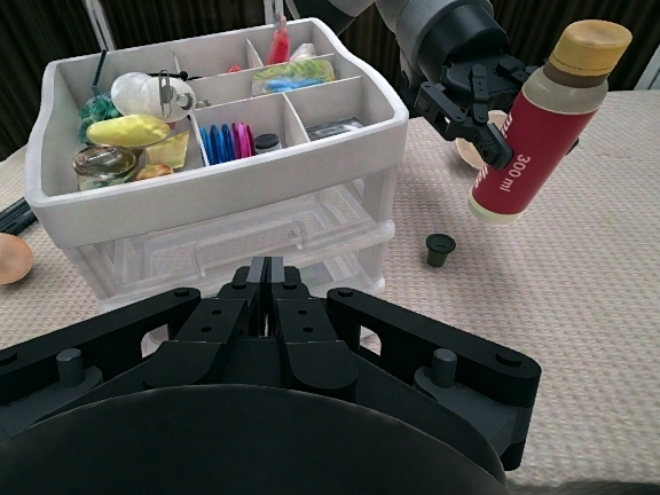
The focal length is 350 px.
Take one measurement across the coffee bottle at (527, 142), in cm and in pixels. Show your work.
True size ≈ 14.6 cm
Opposite edges: (474, 216), (577, 74)
Apparent size = √((577 − 474)² + (216 − 74)²) = 175 px
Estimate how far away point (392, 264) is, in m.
0.40
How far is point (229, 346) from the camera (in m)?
0.08
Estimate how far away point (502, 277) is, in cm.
37.5
